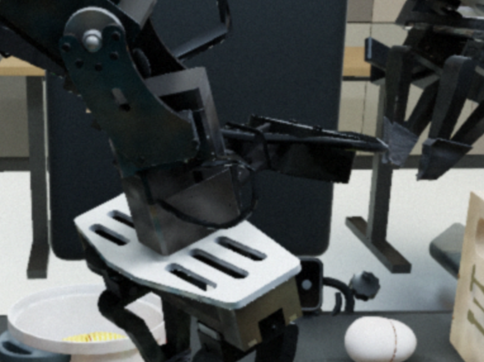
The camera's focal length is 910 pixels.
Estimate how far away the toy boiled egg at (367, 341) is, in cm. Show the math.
Physical size ≈ 3.8 cm
Edge pixels: (344, 341), (396, 341)
Apparent size = 396 - 344 = 52 px
Depth = focal length * physical size / apparent size = 910 * 3.8 / 52 = 66.5 cm
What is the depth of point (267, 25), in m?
1.296
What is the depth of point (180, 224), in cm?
43.7
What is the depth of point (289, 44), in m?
1.308
